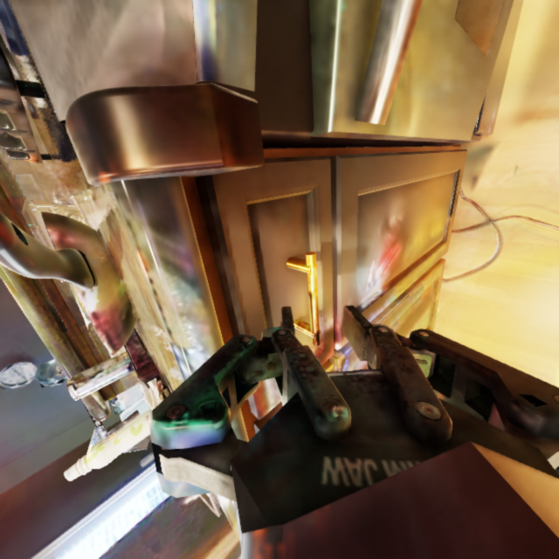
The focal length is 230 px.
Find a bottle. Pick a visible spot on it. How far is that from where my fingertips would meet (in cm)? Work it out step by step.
Where the fingertips would meet: at (316, 318), depth ~ 16.7 cm
Bottle: at (125, 438), depth ~ 50.5 cm
Ahead = object depth - fingertip depth = 50.5 - 16.7 = 33.8 cm
Right of the fingertips ~ -37.0 cm
Down from the fingertips ~ 32.4 cm
Total distance = sqrt(ahead**2 + right**2 + down**2) = sqrt(33.8**2 + (-37.0)**2 + 32.4**2) = 59.7 cm
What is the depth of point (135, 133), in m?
0.09
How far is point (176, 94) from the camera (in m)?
0.09
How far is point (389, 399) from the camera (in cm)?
7.7
